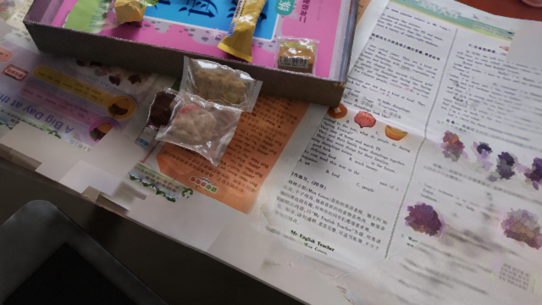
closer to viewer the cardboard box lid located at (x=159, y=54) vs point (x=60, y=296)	The cardboard box lid located at (x=159, y=54)
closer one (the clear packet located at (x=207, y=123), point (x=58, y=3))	The clear packet located at (x=207, y=123)
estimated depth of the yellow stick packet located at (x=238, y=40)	47.6 cm
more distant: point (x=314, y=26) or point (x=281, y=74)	Point (x=314, y=26)
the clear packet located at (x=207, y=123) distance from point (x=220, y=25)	13.5 cm
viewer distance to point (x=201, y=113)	42.8 cm
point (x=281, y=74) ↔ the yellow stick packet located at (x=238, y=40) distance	6.5 cm
